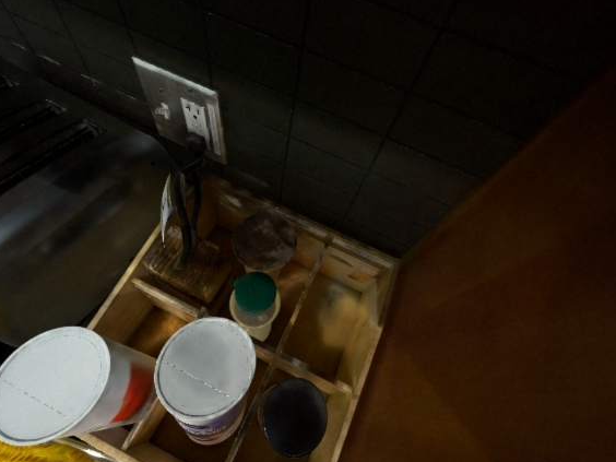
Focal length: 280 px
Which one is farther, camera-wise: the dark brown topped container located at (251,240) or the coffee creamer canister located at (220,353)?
The dark brown topped container.
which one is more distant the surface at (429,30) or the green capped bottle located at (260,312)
The green capped bottle located at (260,312).
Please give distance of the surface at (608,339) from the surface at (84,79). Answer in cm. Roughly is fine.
About 57cm.
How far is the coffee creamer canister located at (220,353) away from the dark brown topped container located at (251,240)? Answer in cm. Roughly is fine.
About 16cm.
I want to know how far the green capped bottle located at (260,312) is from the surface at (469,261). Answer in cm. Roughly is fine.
About 19cm.
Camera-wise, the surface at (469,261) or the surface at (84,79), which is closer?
The surface at (469,261).
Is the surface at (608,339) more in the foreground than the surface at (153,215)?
Yes.
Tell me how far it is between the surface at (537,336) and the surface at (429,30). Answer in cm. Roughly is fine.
About 20cm.
